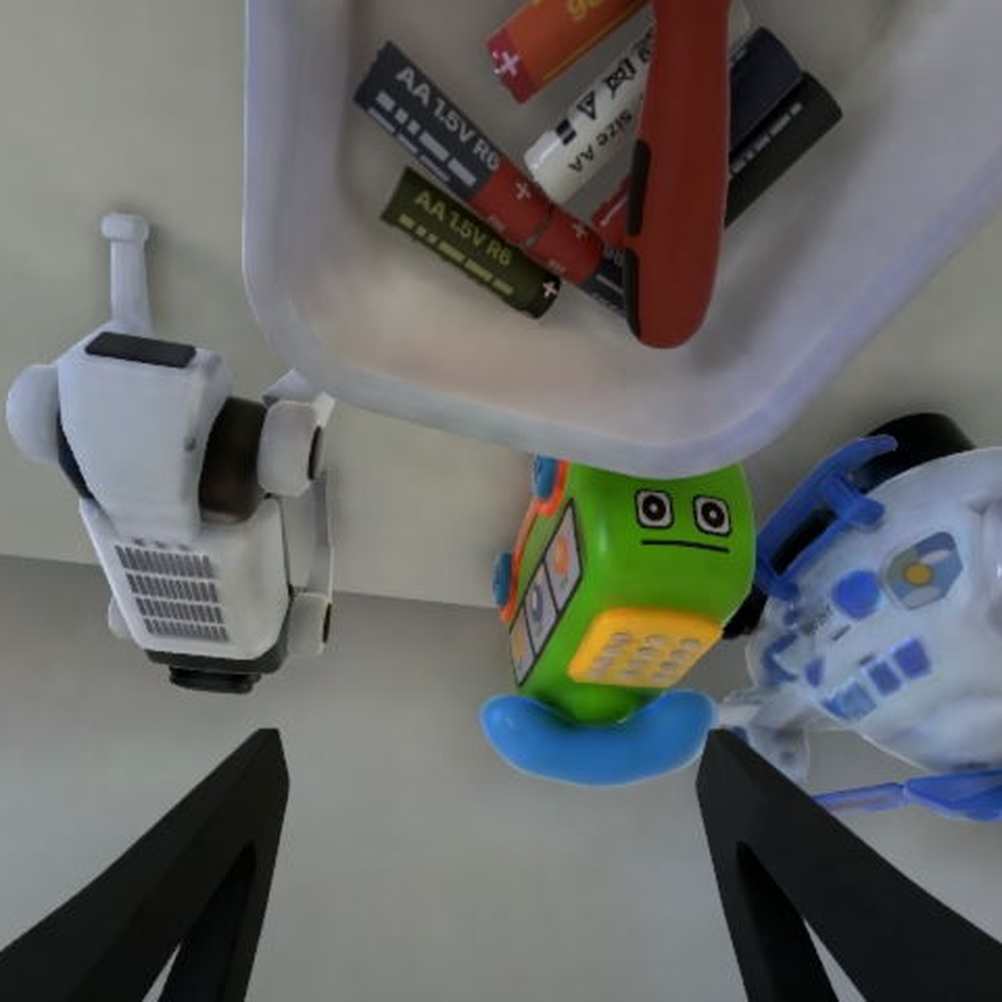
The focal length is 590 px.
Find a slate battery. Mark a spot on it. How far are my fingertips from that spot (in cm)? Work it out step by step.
Where the fingertips would meet: at (493, 753), depth: about 9.6 cm
Slate battery: at (481, 184), depth: about 13.6 cm
Forward = object depth - fingertip depth = 13.6 - 9.6 = 4.0 cm
Right of the fingertips: about -0.2 cm
Down from the fingertips: about -11.4 cm
Distance = sqrt(forward^2 + right^2 + down^2) = sqrt(4.0^2 + (-0.2)^2 + (-11.4)^2) = 12.1 cm
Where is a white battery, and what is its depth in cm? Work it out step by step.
Position in the image: (604, 117)
Edge pixels: (584, 94), (631, 139)
Apparent size = sqrt((631 - 584)^2 + (139 - 94)^2) = 65 px
Physical size: about 1.4 cm
Distance = focal length * physical size / apparent size = 590 * 1.4 / 65 = 12.7 cm
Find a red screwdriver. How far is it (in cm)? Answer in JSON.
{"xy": [683, 59], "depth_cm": 10.8}
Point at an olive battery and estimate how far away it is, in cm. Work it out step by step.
Position in the image: (416, 203)
Edge pixels: (389, 190), (555, 300)
Apparent size = sqrt((555 - 389)^2 + (300 - 190)^2) = 199 px
Physical size: about 4.9 cm
Distance = focal length * physical size / apparent size = 590 * 4.9 / 199 = 14.5 cm
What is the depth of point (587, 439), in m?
0.143
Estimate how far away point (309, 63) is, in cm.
10.4
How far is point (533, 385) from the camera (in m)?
0.150
